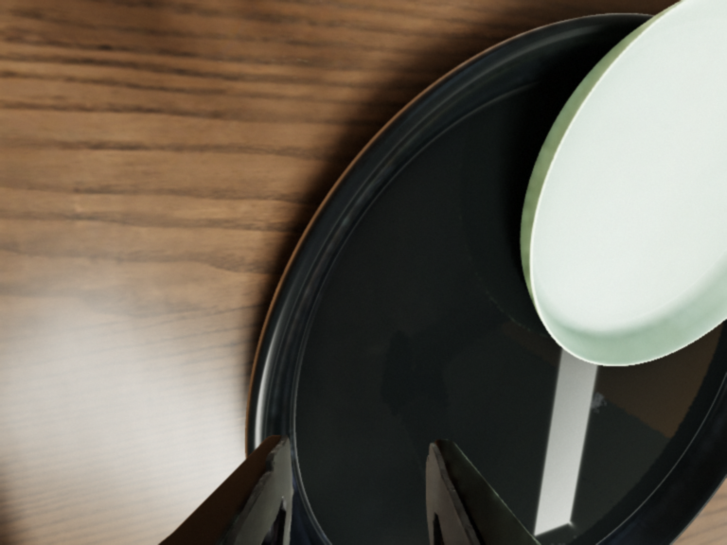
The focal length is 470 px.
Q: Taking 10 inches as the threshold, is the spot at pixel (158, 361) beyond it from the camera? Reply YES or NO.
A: NO
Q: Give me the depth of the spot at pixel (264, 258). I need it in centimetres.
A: 18.8 centimetres
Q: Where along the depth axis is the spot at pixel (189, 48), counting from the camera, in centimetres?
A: 15.8 centimetres
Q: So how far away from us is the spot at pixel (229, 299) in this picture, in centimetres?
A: 18.7 centimetres
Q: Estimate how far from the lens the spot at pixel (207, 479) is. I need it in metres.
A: 0.206 metres
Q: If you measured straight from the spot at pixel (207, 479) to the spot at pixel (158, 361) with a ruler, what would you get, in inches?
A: 2.4 inches
